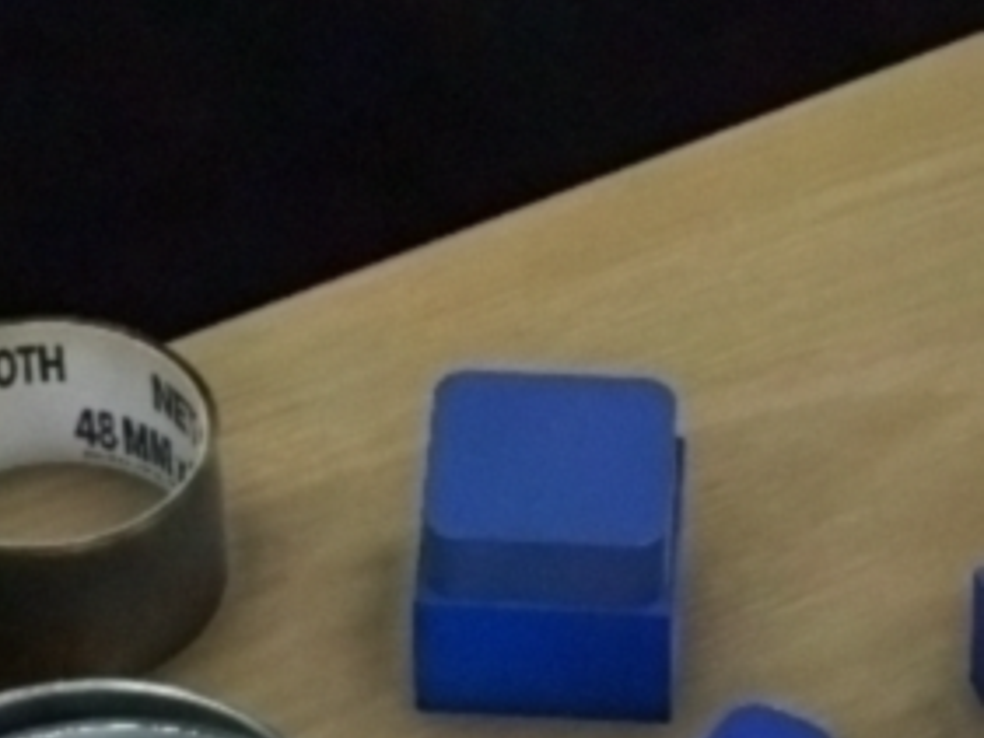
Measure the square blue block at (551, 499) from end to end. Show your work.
Real size ≈ 8.4 cm
Edge pixels: (541, 716), (558, 374)
Apparent size = √((558 − 541)² + (716 − 374)²) = 342 px
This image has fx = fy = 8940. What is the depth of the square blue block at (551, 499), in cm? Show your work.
Distance from the camera = focal length × real size / apparent size = 8940 × 8.4 / 342 = 219.6 cm
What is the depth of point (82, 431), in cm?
225.8
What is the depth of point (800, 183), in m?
2.331
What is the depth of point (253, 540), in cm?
224.1
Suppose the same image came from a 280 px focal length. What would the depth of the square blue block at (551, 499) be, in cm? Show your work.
Distance from the camera = focal length × real size / apparent size = 280 × 8.4 / 342 = 6.9 cm
